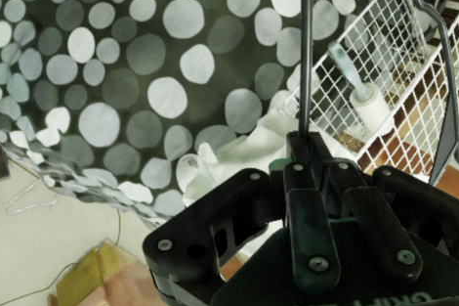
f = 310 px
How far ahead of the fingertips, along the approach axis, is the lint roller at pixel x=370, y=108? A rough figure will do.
36 cm.
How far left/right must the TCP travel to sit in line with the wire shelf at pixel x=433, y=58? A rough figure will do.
Right by 23 cm.
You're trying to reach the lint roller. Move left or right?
Right.
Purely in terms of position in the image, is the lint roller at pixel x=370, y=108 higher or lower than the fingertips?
Higher.
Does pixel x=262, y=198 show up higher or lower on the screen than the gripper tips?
Lower.
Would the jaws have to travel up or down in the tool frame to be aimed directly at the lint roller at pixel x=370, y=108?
Down.
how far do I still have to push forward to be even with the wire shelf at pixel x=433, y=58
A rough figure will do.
23 cm.
